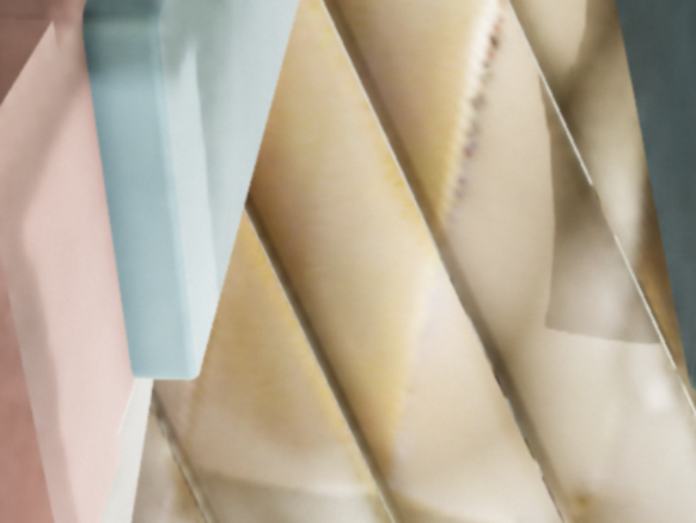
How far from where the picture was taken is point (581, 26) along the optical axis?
0.164 m

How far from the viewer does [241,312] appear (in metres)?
0.175

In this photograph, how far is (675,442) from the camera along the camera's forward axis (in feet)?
0.574

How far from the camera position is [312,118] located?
16.9 cm

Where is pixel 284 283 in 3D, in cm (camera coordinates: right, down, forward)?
(-0.8, 0.3, 17.7)

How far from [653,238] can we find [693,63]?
4.23 inches

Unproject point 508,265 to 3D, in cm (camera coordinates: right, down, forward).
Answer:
(2.0, 0.0, 17.1)

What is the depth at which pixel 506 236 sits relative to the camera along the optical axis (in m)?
0.170

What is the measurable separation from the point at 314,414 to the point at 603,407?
37mm

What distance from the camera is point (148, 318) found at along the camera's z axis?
0.063 metres

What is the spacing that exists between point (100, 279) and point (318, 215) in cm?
11.3

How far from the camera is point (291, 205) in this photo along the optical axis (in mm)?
172

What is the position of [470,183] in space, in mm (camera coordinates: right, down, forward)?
(15, -10, 169)

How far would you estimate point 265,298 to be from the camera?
176mm

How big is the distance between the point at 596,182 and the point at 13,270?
0.131 meters

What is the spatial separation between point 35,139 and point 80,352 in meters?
0.011

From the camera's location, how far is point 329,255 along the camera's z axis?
17.2 cm
